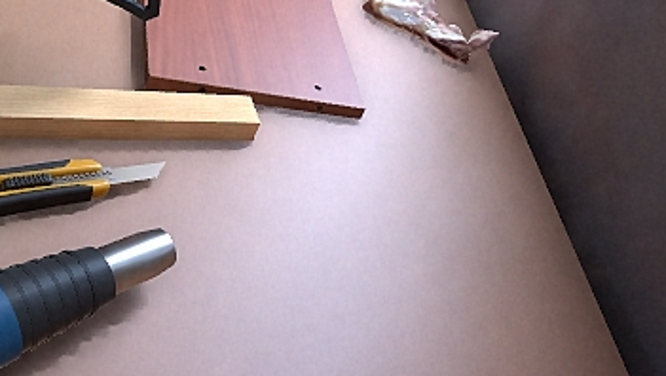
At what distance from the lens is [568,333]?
75.9 cm

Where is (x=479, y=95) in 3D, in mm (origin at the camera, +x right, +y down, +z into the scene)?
(201, -126, 1002)

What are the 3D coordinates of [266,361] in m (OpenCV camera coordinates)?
(-0.050, 0.139, 0.621)

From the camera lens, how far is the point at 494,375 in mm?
689

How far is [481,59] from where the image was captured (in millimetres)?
1069

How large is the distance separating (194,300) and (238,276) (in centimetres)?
4.6

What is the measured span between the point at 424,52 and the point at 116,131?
1.525ft

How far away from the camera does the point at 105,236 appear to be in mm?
650

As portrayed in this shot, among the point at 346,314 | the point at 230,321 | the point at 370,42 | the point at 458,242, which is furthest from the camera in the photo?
the point at 370,42

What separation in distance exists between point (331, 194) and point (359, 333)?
0.529 ft

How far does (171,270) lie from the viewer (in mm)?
649

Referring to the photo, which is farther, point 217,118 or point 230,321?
point 217,118

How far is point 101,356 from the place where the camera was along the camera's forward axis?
581mm

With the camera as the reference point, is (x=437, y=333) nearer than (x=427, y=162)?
Yes

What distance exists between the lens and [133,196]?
687 mm

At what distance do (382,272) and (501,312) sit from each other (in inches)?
5.21

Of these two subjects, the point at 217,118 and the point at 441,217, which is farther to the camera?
the point at 441,217

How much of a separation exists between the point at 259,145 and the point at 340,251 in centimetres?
14.5

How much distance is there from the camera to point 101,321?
1.965 feet

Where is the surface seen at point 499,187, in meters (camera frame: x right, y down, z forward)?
(0.203, -0.001, 0.883)

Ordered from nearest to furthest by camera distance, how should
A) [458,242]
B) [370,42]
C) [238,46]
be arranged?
1. [458,242]
2. [238,46]
3. [370,42]

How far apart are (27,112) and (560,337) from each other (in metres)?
0.54

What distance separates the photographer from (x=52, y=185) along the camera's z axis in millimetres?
652
